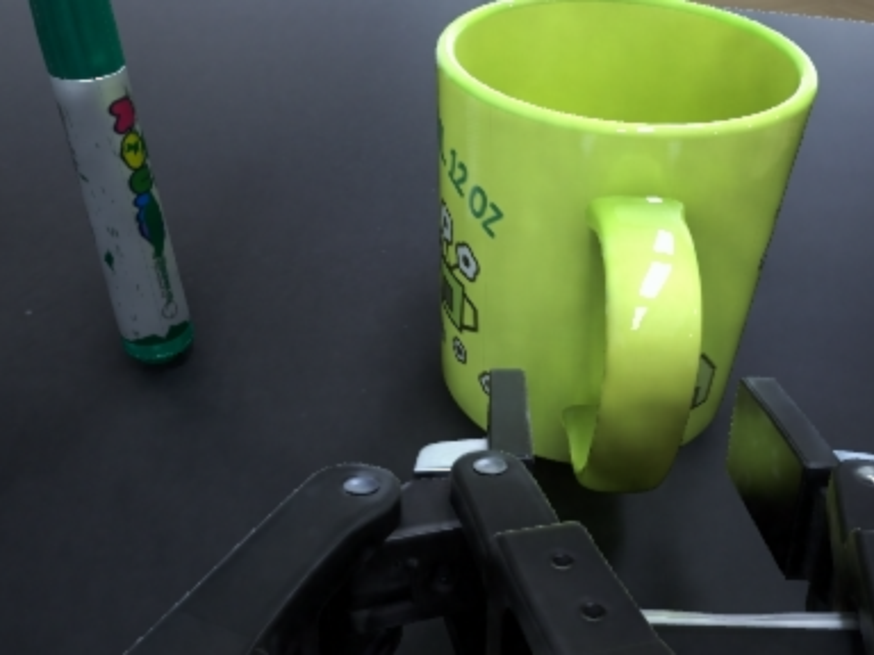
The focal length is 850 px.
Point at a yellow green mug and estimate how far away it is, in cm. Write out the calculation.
Location: (558, 274)
Edge pixels: (439, 246), (768, 246)
Apparent span = 768 - 439 = 329 px
True span ~ 7.8 cm
Depth = focal length * true span / apparent span = 850 * 7.8 / 329 = 20.2 cm
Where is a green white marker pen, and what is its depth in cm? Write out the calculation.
Location: (149, 255)
Edge pixels: (91, 223), (161, 205)
Apparent span = sqrt((161 - 91)**2 + (223 - 205)**2) = 72 px
True span ~ 1.8 cm
Depth = focal length * true span / apparent span = 850 * 1.8 / 72 = 21.2 cm
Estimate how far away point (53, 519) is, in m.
0.20
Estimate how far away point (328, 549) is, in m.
0.10
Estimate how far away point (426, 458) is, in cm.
13.6
